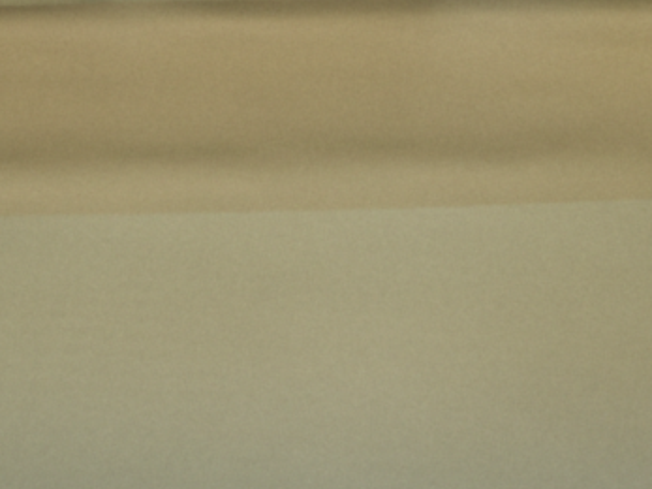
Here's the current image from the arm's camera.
Estimate the distance between the camera and the point at (x=320, y=2). Give it in millimetres.
It's about 143 millimeters away.
Determine whether the point at (x=380, y=459) or the point at (x=647, y=241) is closer to the camera.
The point at (x=380, y=459), I think.
What's the camera's distance to the point at (x=611, y=316), in millimetres?
Around 85 millimeters.
Estimate the distance between the camera and the point at (x=414, y=117). Give it in millimetres.
It's about 115 millimeters away.
distance the point at (x=320, y=2) and the point at (x=316, y=377)
Give it in millimetres.
approx 73 millimeters
